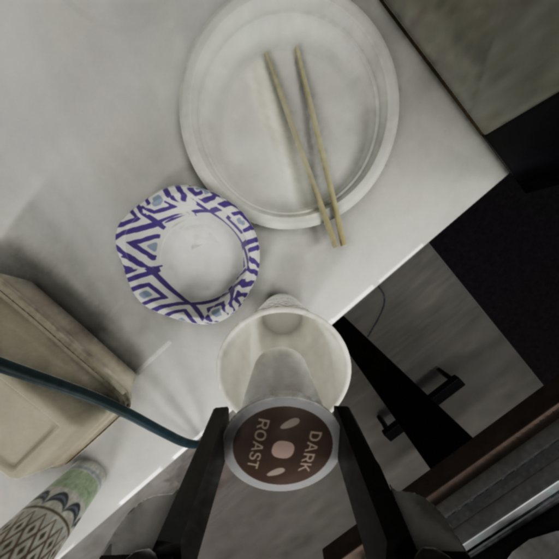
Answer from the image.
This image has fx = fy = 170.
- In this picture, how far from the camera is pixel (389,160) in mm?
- approximately 196 millimetres
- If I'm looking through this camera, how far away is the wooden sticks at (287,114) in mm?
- approximately 176 millimetres
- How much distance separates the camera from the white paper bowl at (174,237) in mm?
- approximately 207 millimetres
